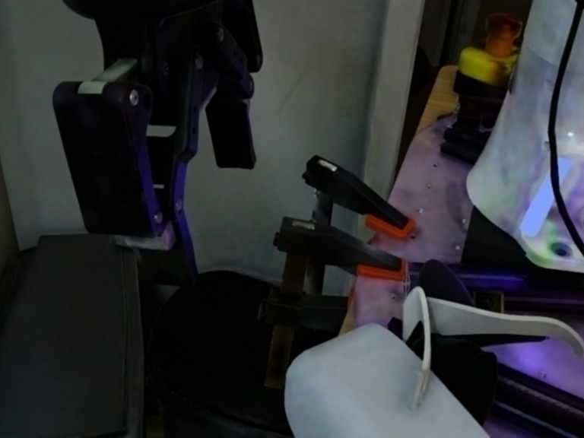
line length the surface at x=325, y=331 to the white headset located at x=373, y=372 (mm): 848
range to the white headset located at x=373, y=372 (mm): 430
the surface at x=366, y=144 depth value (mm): 1278
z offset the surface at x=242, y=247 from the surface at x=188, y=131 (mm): 1110
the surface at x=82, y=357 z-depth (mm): 1107
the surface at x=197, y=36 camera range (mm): 310
